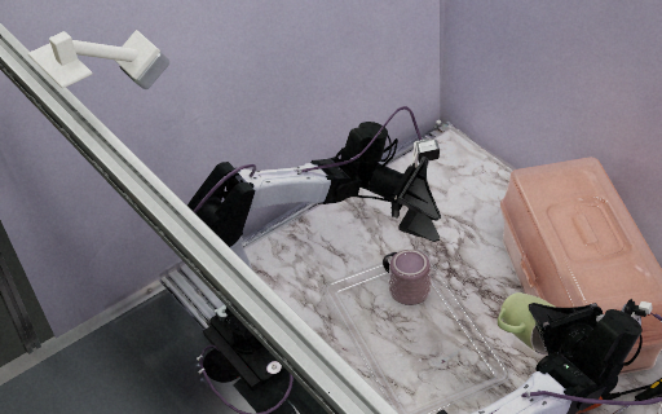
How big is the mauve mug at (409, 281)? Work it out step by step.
True size ≈ 11.9 cm
Edge pixels: (403, 249), (414, 305)
Size in the image = √((414 - 403)² + (305 - 249)²) = 57 px
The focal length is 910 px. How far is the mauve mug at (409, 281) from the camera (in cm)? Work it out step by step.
Depth = focal length · true size / size in the image = 910 · 11.9 / 57 = 190.0 cm
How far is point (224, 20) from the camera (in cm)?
176.0
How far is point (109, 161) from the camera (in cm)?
86.7
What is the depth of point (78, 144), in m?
0.92
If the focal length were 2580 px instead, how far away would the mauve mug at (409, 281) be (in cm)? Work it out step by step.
Depth = focal length · true size / size in the image = 2580 · 11.9 / 57 = 538.6 cm
